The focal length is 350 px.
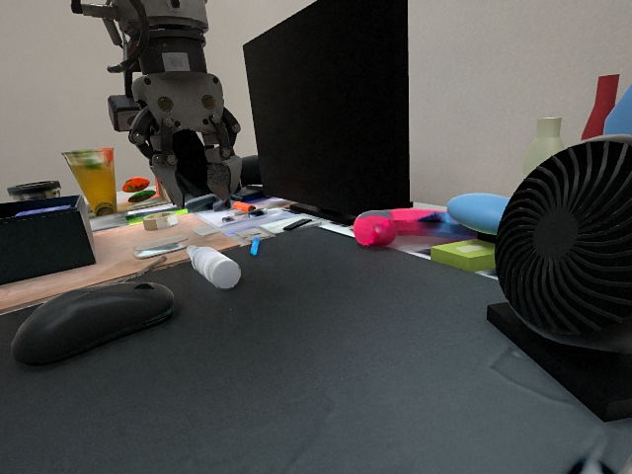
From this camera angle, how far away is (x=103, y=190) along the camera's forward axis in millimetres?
777

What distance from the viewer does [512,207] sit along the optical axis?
0.776 ft

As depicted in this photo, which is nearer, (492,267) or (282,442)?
(282,442)

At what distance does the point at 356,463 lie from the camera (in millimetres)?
159

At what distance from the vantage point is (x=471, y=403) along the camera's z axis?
0.19 m

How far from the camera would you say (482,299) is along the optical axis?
11.24 inches

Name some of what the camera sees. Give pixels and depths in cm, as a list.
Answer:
- black computer mouse (94,312): 26.5 cm
- black monitor (343,57): 44.9 cm
- white spray bottle (203,263): 35.8 cm
- small green box (469,250): 35.5 cm
- black open box (27,234): 42.1 cm
- clear plastic container (143,252): 48.4 cm

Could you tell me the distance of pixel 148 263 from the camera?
0.45m

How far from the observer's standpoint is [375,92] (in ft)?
1.37

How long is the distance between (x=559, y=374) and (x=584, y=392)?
16mm

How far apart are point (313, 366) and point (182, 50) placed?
10.87 inches

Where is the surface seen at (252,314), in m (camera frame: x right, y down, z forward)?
(-0.055, 0.067, 0.297)

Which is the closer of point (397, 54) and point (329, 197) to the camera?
point (397, 54)

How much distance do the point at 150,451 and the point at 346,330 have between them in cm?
14.2

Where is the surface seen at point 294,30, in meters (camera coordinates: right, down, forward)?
(-0.032, -0.309, 0.518)

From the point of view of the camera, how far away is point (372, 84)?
1.374 ft

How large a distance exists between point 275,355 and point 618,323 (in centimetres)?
19.0
